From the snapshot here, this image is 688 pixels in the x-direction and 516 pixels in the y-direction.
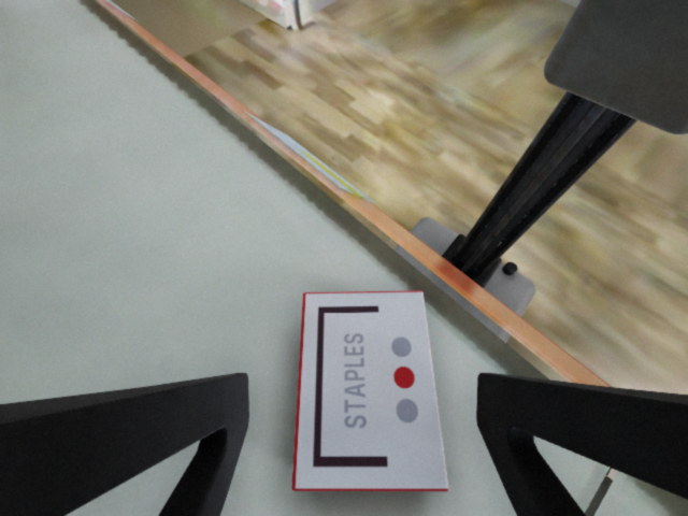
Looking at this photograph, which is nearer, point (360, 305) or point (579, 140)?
point (360, 305)

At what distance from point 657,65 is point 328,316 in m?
0.403

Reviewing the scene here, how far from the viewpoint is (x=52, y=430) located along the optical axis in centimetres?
2.8

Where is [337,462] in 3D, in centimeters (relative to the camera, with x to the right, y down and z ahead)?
(-0.2, 5.3, 7.7)

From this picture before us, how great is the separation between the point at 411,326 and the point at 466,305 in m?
0.966

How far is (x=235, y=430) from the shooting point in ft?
0.227

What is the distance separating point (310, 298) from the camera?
0.318 feet

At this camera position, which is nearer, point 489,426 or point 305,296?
point 489,426

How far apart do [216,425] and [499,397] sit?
0.201 feet

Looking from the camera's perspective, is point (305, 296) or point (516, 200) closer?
point (305, 296)

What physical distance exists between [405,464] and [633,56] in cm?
41.5

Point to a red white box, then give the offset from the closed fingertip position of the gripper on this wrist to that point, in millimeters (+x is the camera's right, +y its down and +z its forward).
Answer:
(375, 421), offset (4, 7, 1)

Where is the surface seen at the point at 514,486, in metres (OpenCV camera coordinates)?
(0.035, 0.047, 0.062)

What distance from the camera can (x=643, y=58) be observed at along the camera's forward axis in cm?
28.1

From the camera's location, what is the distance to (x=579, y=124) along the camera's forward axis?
0.456 m

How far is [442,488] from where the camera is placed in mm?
74

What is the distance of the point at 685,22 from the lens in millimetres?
251

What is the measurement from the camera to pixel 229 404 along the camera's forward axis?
6.5 centimetres
